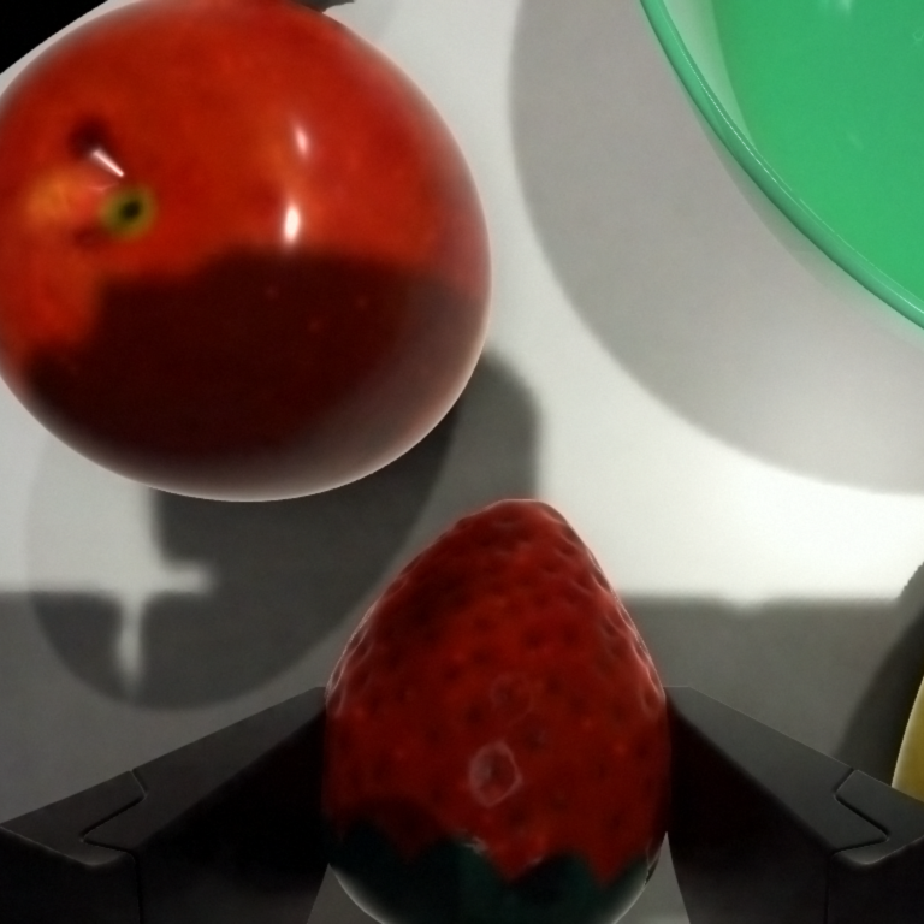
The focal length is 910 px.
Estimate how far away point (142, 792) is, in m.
0.076
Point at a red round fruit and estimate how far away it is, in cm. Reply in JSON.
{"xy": [341, 254], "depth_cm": 11.2}
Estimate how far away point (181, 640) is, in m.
0.185
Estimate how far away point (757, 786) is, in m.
0.077
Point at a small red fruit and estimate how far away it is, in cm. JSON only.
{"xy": [433, 748], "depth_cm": 9.1}
